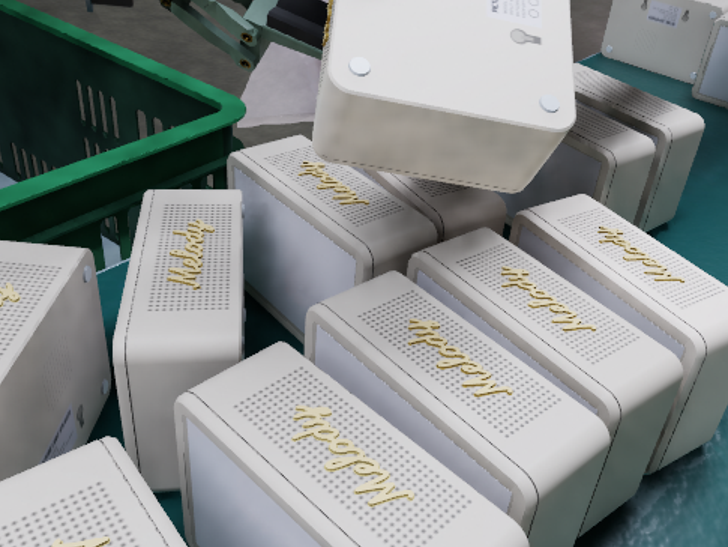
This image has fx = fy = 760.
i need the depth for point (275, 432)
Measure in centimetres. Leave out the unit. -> 29.4
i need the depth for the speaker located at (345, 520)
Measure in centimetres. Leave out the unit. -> 26.3
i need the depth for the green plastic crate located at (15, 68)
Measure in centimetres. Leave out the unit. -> 78.8
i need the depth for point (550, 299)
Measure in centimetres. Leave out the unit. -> 37.4
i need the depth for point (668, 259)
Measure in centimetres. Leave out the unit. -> 41.3
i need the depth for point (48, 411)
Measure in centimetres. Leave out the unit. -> 35.6
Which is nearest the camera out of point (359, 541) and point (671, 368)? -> point (359, 541)
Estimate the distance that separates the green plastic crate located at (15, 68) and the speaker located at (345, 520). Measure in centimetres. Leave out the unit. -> 69.2
